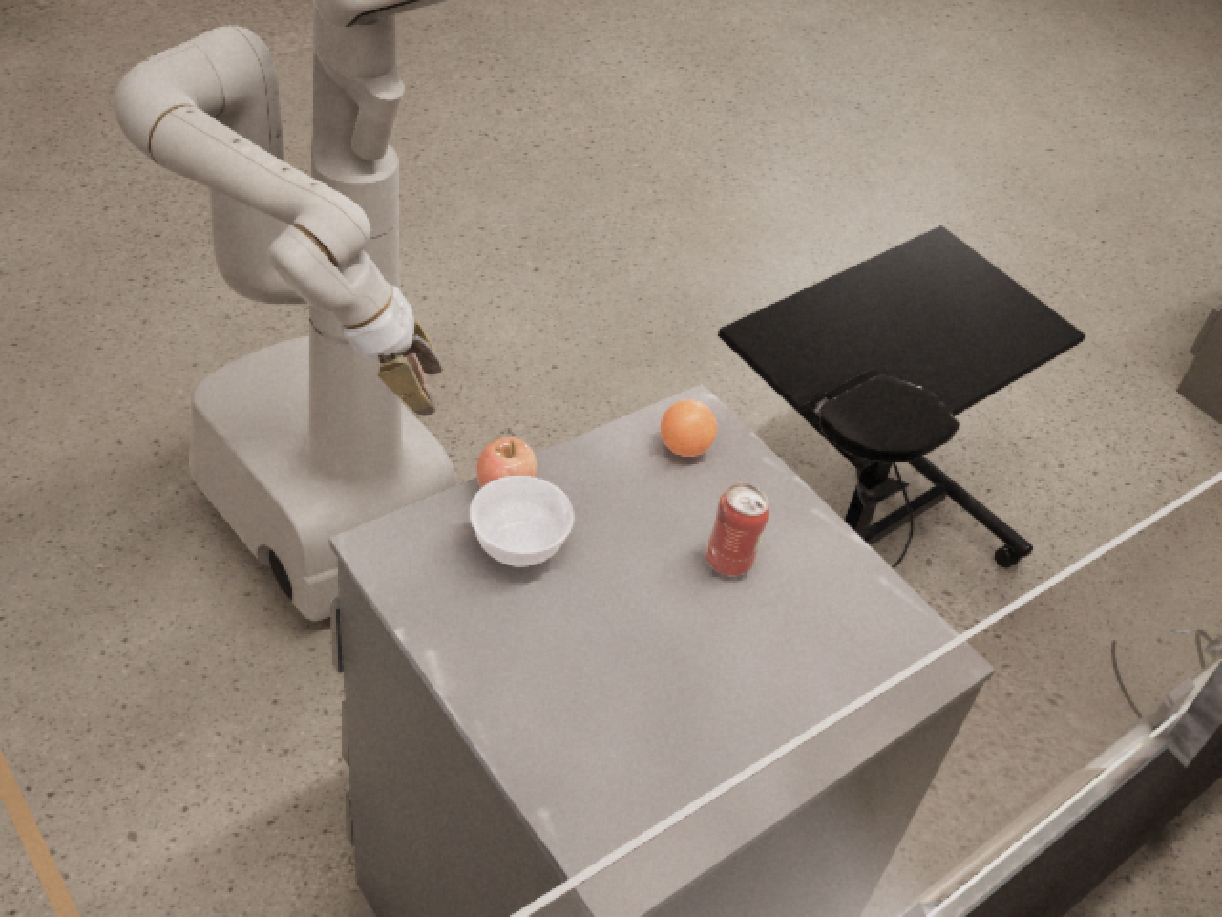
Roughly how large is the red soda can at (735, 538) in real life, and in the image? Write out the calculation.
Actual size: about 12.1 cm
Endpoints: (725, 574), (751, 485)
Apparent size = sqrt((751 - 725)^2 + (574 - 485)^2) = 93 px
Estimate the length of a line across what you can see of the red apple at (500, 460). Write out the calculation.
Actual size: about 7.4 cm
Endpoints: (477, 465), (534, 454)
Apparent size = sqrt((534 - 477)^2 + (465 - 454)^2) = 58 px
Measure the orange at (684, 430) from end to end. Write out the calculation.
Actual size: about 7.7 cm
Endpoints: (668, 447), (708, 408)
Apparent size = sqrt((708 - 668)^2 + (447 - 408)^2) = 56 px
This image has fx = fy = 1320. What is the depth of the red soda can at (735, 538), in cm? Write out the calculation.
Depth = focal length * actual size / apparent size = 1320 * 12.1 / 93 = 171.7 cm
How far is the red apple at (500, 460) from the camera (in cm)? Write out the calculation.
Depth = focal length * actual size / apparent size = 1320 * 7.4 / 58 = 168.4 cm
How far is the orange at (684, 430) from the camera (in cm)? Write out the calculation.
Depth = focal length * actual size / apparent size = 1320 * 7.7 / 56 = 181.5 cm
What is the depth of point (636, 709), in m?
1.537
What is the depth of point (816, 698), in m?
1.576
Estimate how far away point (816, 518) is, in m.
1.784
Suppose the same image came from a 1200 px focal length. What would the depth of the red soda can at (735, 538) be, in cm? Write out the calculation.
Depth = focal length * actual size / apparent size = 1200 * 12.1 / 93 = 156.1 cm
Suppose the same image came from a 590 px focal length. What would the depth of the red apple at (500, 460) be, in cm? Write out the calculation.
Depth = focal length * actual size / apparent size = 590 * 7.4 / 58 = 75.3 cm
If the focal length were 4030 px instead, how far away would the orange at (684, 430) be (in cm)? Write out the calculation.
Depth = focal length * actual size / apparent size = 4030 * 7.7 / 56 = 554.1 cm
